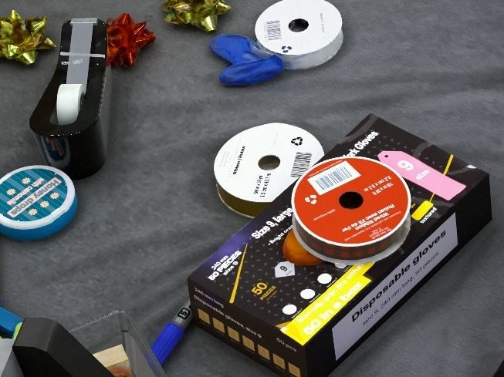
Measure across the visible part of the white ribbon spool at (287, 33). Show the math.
Physical size ≈ 8.2 cm
Edges: (255, 33), (342, 33)
Size in pixels = 342 - 255 = 87 px
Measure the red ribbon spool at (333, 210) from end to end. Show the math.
Physical size ≈ 9.7 cm
Edges: (292, 210), (409, 210)
Size in pixels = 409 - 292 = 117 px
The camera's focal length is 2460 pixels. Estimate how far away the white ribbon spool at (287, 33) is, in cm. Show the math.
Distance = focal length × physical size / size in pixels = 2460 × 8.2 / 87 = 231.9 cm
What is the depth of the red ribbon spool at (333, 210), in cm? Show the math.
Distance = focal length × physical size / size in pixels = 2460 × 9.7 / 117 = 203.9 cm
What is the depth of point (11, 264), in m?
2.17
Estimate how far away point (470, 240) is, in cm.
211.8
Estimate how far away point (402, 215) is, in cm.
203.1
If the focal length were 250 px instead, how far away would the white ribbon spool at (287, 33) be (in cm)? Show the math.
Distance = focal length × physical size / size in pixels = 250 × 8.2 / 87 = 23.6 cm
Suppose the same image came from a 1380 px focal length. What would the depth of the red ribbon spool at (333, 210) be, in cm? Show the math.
Distance = focal length × physical size / size in pixels = 1380 × 9.7 / 117 = 114.4 cm
